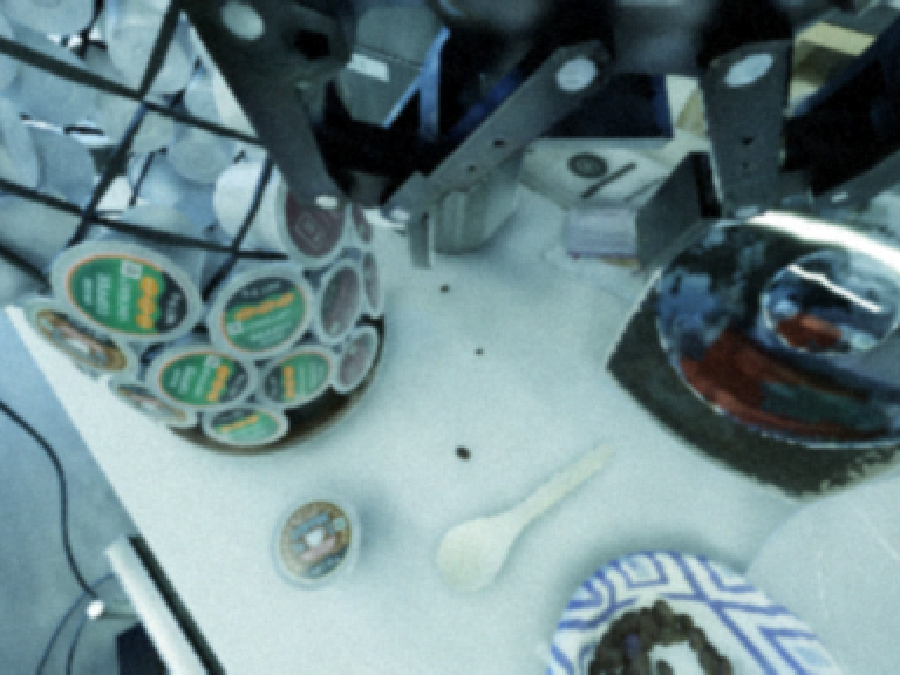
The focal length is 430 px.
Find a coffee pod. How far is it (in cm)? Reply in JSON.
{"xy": [331, 533], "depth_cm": 24.3}
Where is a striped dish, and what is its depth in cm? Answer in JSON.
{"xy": [730, 601], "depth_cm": 24.0}
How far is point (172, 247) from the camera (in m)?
0.17
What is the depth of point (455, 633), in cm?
25.6
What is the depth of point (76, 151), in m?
0.23
